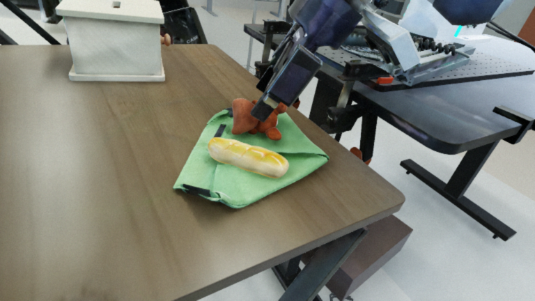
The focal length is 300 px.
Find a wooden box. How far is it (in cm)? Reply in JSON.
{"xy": [107, 31], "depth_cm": 47.6}
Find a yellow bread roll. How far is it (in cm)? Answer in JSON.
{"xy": [246, 156], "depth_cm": 34.5}
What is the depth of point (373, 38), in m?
0.367
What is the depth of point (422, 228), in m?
1.388
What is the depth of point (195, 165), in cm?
35.9
